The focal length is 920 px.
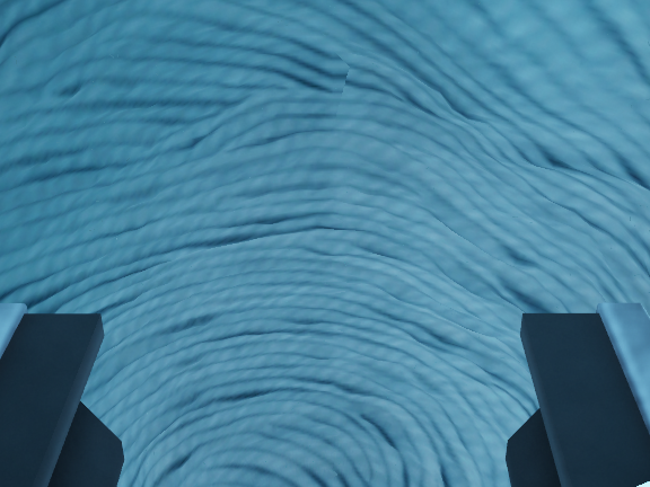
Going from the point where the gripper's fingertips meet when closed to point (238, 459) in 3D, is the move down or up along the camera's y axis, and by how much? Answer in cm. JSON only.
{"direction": "down", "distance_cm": 3.6}

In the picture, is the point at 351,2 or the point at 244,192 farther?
the point at 244,192

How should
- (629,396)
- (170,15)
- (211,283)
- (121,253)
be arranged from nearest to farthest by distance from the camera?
(629,396) < (170,15) < (121,253) < (211,283)

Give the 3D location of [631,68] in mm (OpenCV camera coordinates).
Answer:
(40, -23, 119)

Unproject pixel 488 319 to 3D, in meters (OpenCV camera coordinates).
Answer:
(0.032, 0.015, 0.180)

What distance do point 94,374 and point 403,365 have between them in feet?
0.226

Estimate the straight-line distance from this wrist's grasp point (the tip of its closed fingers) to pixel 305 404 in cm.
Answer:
12.2

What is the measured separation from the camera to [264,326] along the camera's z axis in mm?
196

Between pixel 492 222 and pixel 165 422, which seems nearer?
pixel 492 222

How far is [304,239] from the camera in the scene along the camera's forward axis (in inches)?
7.06

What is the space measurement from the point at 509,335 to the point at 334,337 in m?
0.040

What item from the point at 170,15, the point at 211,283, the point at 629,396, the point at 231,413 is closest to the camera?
the point at 629,396

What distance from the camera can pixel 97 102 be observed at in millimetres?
132

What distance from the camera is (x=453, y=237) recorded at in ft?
0.557

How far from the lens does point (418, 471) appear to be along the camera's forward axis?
216 mm

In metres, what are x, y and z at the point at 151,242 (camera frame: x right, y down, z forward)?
(-0.030, 0.000, 0.161)

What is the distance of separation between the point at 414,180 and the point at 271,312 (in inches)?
1.93

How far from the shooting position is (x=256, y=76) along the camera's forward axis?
0.147m

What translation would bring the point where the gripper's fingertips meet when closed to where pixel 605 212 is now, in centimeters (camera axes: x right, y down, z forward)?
(4.4, -1.9, 4.5)

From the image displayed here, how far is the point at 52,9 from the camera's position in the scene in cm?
11.5

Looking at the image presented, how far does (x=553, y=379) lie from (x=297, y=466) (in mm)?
151

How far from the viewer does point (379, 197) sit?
0.169 m

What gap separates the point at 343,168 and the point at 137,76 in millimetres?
46

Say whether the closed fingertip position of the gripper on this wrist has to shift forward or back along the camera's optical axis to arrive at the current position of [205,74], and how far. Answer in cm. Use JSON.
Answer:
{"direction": "forward", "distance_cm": 4.5}

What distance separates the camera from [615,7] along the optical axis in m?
0.118

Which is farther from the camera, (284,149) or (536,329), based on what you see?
(284,149)
